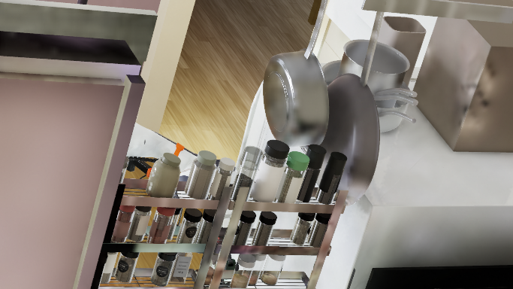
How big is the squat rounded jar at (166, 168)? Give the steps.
Real size: about 10.4 cm
Edge pixels: (158, 197), (171, 153)
Size in the image = sqrt((171 - 158)^2 + (197 - 153)^2) = 46 px
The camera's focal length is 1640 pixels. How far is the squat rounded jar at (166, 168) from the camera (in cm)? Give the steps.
Distance from the camera = focal length * real size / size in the image = 1640 * 10.4 / 46 = 370.8 cm
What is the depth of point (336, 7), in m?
5.967
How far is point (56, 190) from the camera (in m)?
3.472
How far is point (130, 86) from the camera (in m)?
3.389
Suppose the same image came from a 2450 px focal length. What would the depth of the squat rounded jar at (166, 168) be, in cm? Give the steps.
Distance from the camera = focal length * real size / size in the image = 2450 * 10.4 / 46 = 553.9 cm
